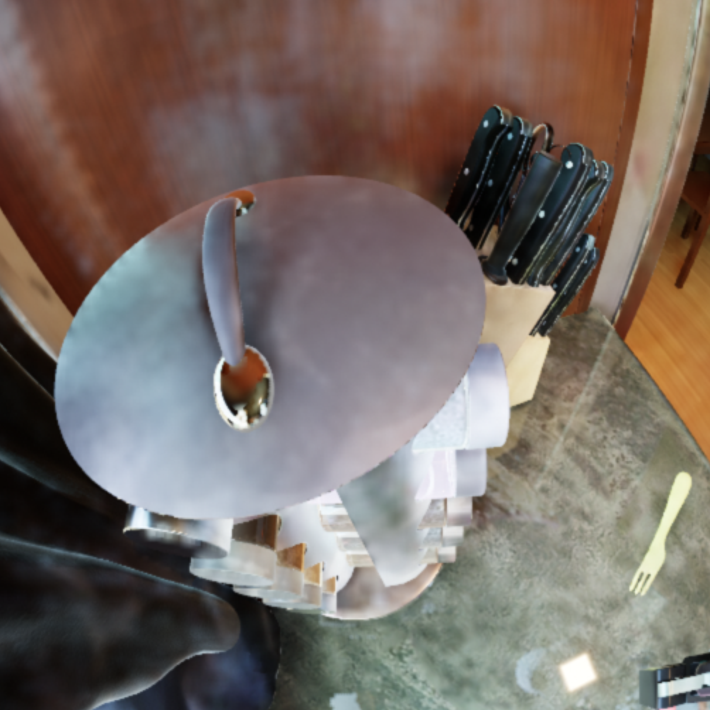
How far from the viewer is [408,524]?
22.5cm

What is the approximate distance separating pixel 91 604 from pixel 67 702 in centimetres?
4.6

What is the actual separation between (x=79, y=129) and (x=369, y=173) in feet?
0.786

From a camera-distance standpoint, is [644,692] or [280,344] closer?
[280,344]

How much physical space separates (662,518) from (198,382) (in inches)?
18.87

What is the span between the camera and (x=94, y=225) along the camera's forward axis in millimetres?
311

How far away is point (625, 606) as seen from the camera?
1.059 feet

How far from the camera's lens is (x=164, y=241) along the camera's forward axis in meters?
0.192

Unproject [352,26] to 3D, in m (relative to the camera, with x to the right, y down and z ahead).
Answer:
(-0.003, -0.238, 0.255)

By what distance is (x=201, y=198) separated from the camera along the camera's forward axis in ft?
1.075

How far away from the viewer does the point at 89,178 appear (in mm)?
282

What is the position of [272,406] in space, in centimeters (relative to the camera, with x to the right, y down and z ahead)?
(-2.4, 1.5, 12.4)

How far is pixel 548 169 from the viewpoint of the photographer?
26.2 cm

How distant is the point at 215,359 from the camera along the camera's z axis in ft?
0.440

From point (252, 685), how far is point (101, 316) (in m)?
0.337

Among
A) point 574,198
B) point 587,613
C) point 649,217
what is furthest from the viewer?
point 649,217

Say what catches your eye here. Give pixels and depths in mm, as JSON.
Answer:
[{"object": "lime green plastic utensil", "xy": [652, 555], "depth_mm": 344}, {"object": "knife", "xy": [519, 143], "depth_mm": 291}]

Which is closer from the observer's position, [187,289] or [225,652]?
[187,289]
